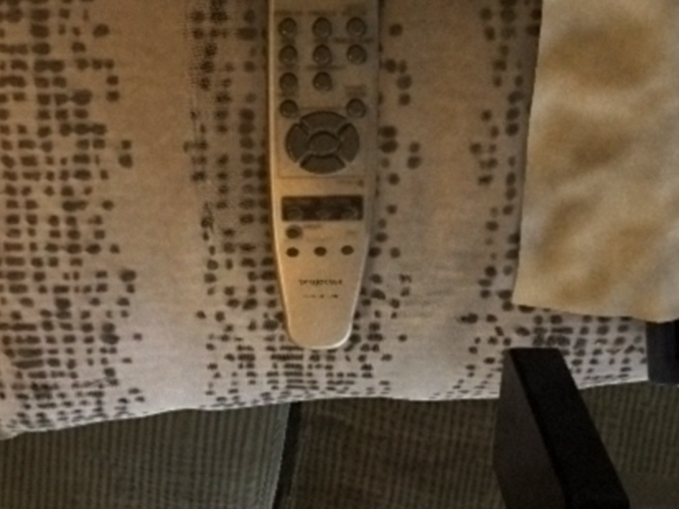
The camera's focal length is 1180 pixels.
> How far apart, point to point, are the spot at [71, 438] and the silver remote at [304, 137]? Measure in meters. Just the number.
0.302
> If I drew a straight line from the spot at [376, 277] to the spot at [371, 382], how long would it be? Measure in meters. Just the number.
0.068
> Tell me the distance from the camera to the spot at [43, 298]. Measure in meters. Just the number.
0.515
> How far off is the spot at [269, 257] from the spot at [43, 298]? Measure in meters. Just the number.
0.103
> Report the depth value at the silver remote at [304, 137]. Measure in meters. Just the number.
0.479
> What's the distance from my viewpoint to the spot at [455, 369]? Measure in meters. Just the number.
0.553
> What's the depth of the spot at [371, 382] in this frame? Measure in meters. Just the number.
0.559
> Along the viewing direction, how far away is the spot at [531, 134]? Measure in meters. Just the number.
0.497
